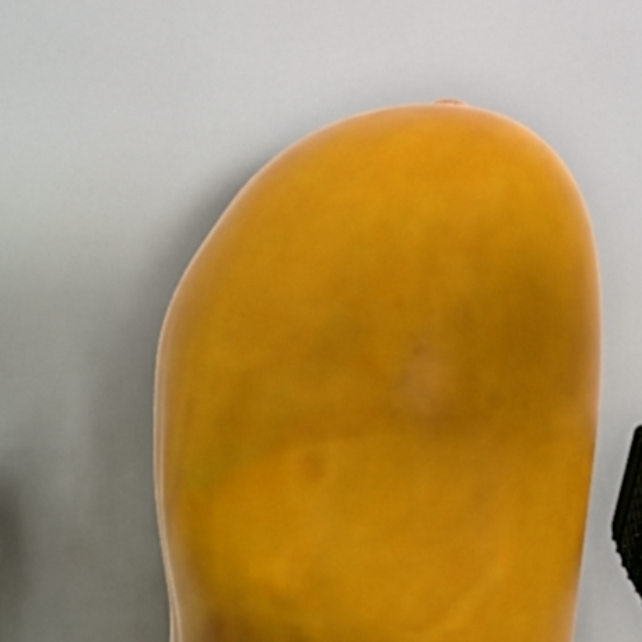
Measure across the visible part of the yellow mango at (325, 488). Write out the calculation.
Actual size ≈ 5.3 cm
Edge pixels: (155, 488), (589, 488)
Apparent size = 589 - 155 = 434 px
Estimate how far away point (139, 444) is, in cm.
13.9
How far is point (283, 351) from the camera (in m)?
0.08
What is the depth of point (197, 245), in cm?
13.2
